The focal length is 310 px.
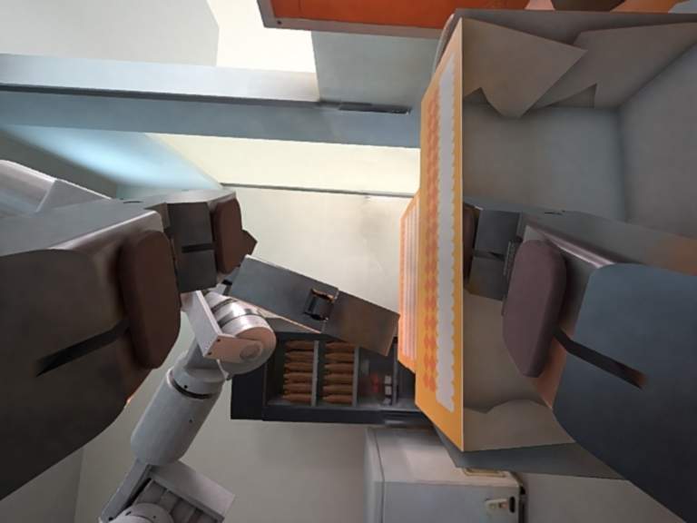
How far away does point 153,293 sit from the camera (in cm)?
6.7

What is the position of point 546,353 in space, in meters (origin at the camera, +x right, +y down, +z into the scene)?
(0.041, 0.019, 0.064)

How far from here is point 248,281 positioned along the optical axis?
0.230 m

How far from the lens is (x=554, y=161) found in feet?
0.579

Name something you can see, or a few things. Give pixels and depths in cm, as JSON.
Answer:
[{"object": "yellow-orange box", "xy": [405, 222], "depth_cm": 35.5}]

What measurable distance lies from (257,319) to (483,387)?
359mm

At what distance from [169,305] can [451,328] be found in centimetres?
9.5

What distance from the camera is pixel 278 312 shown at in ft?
0.739

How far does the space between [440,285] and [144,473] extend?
612 millimetres

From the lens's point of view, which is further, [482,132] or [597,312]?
[482,132]

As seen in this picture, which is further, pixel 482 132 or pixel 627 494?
pixel 627 494

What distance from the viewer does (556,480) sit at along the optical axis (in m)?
1.467

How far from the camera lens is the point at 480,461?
4.15 inches

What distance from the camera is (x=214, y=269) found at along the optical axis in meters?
0.117

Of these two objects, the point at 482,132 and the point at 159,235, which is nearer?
the point at 159,235

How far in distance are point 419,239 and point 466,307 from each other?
44 millimetres

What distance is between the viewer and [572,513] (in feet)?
4.465

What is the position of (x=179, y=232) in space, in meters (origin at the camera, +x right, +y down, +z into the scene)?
(-0.059, -0.010, 0.107)
